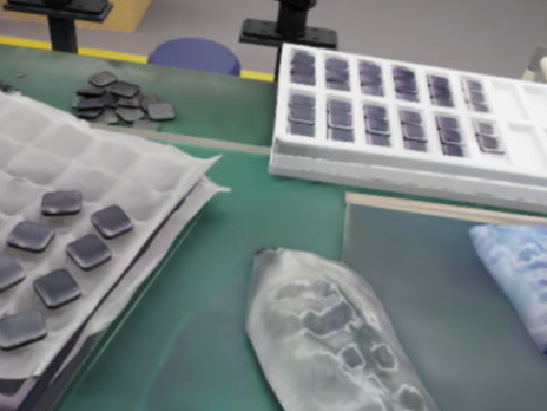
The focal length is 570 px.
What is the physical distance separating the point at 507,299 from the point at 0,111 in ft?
2.394

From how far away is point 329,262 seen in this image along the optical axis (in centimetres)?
70.8

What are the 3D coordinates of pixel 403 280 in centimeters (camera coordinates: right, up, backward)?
(16.8, -9.7, -74.7)

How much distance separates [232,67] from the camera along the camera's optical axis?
168.7cm

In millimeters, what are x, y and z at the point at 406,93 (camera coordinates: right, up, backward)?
(235, 197, -1009)

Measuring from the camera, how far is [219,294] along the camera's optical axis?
0.708 m

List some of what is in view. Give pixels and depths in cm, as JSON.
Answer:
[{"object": "dark grey case", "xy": [11, 273], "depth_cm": 60.8}, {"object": "translucent plastic bag", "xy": [320, 366], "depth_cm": 58.8}]

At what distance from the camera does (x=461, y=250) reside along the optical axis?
2.625 ft

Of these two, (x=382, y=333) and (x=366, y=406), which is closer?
(x=366, y=406)

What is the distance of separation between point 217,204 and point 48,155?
0.783ft

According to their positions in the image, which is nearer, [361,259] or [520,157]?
[361,259]

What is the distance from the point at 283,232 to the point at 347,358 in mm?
243

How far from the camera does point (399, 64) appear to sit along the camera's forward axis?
107.3 centimetres

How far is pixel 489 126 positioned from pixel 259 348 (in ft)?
1.901

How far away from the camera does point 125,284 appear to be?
0.636 m

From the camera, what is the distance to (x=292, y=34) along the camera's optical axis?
117.6 cm

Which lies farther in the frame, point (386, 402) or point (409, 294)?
point (409, 294)

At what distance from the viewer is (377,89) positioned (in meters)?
1.007
